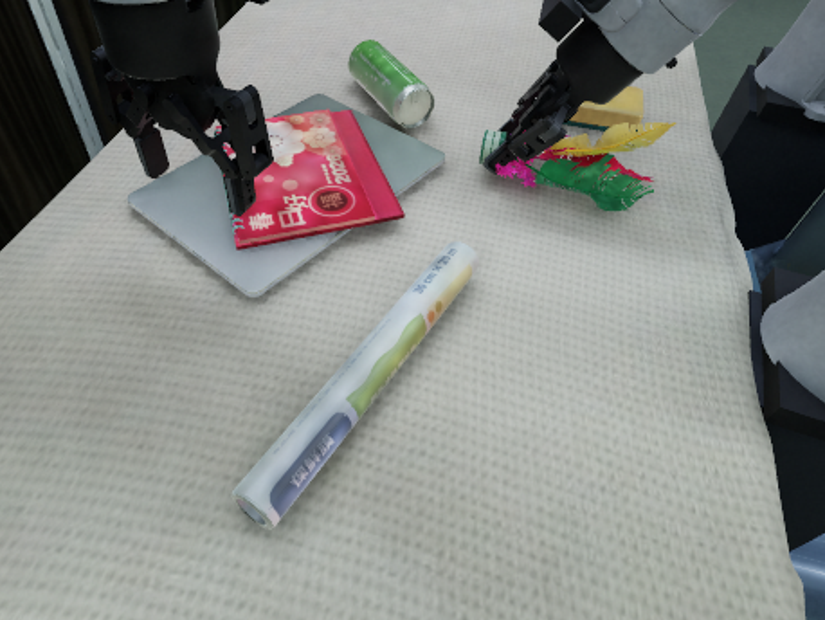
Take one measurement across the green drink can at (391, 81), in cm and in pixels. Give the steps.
Real size ≈ 5.4 cm
Edges: (374, 99), (406, 67)
Apparent size = √((406 - 374)² + (99 - 67)²) = 45 px
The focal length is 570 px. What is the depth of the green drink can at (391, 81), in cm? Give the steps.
Distance = focal length · real size / apparent size = 570 · 5.4 / 45 = 68.4 cm
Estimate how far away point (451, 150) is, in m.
0.70
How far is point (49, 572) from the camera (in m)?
0.38
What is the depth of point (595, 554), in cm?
39.2
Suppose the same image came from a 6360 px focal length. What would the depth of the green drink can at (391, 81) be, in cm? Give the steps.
Distance = focal length · real size / apparent size = 6360 · 5.4 / 45 = 763.2 cm
